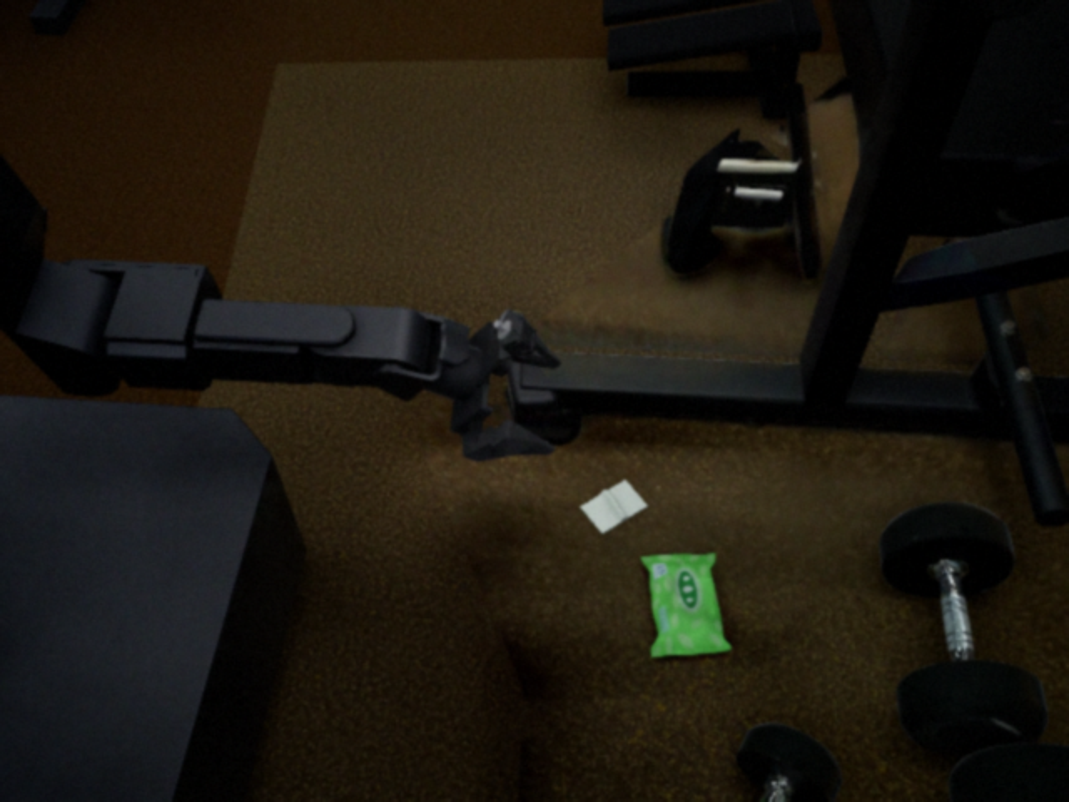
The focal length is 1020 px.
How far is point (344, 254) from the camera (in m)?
1.69
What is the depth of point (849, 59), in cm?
196.6
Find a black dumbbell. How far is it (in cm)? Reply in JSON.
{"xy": [937, 707], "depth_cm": 108.6}
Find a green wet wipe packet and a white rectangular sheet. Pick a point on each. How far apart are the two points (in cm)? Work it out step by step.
Green wet wipe packet: at (678, 598), depth ≈ 126.4 cm
White rectangular sheet: at (600, 508), depth ≈ 137.8 cm
Difference in the image plane ≈ 13.4 cm
Depth difference = 137.8 − 126.4 = 11.4 cm
Distance = √(difference in the image plane² + depth difference²) = √(13.4² + 11.4²) = 17.6 cm
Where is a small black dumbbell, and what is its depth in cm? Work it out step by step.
Pixel: (780, 749)
Edge pixels: (737, 762), (836, 762)
Span in pixels = 836 − 737 = 99 px
Physical span ≈ 11.0 cm
Distance = focal length × physical span / span in pixels = 1020 × 11.0 / 99 = 113.3 cm
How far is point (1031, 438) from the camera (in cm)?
127.4
